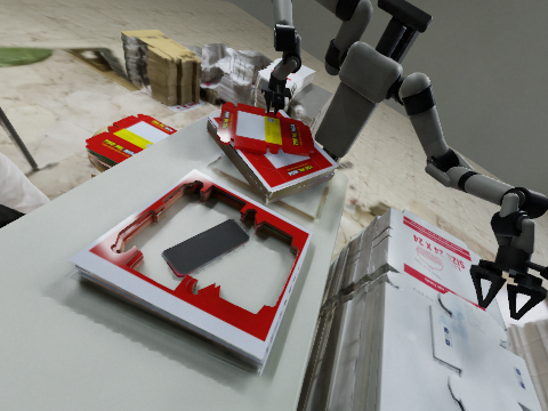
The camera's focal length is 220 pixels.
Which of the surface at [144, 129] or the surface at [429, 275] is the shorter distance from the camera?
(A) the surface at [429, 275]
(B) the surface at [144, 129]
A
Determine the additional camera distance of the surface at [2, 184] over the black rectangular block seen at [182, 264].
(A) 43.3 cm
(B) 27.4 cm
A
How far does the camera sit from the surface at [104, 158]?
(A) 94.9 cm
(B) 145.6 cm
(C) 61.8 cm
A
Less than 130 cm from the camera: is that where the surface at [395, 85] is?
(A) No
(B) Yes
B
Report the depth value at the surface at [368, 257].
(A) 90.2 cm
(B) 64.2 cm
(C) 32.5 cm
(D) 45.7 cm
B
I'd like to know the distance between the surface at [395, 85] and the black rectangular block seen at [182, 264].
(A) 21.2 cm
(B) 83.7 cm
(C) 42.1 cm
B
